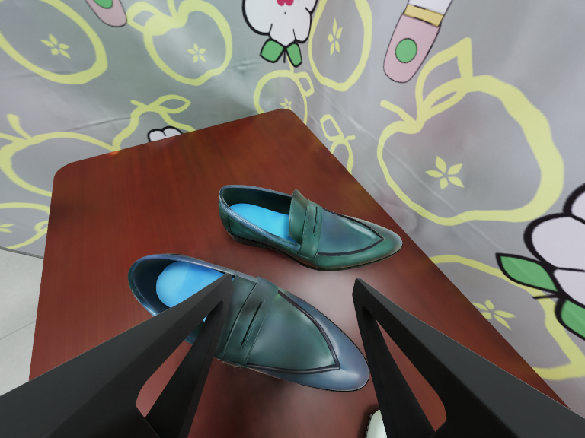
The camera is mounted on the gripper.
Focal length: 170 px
1. I'd like the real length of the dark green leather loafer at pixel (369,241), please.
273 mm, roughly.
2. Would the dark green leather loafer at pixel (369,241) make it through a 51 mm-wide passage?
nope
3. Give me the depth of the dark green leather loafer at pixel (369,241).
It's roughly 276 mm from the lens.
